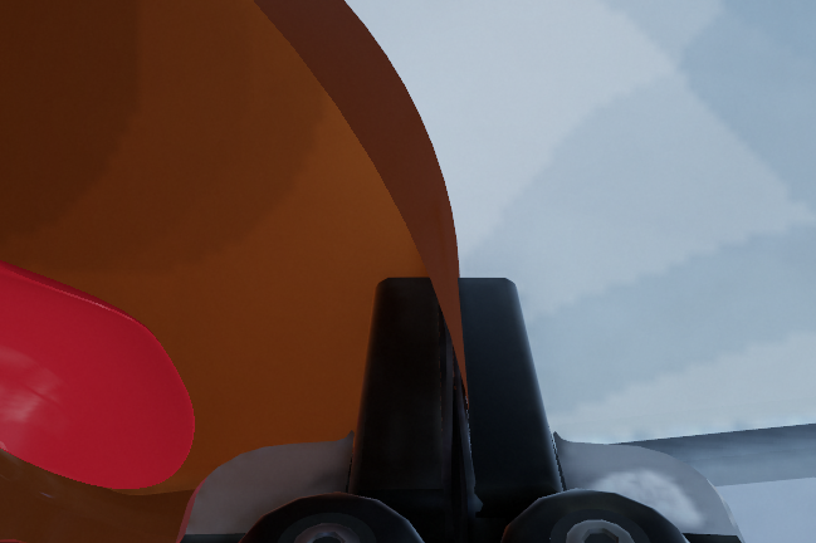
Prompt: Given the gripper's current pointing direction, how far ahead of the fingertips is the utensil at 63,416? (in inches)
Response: ~1.1 inches.

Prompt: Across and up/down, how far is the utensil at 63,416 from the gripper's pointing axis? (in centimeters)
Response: 5.5 centimeters to the left, 2.7 centimeters down.

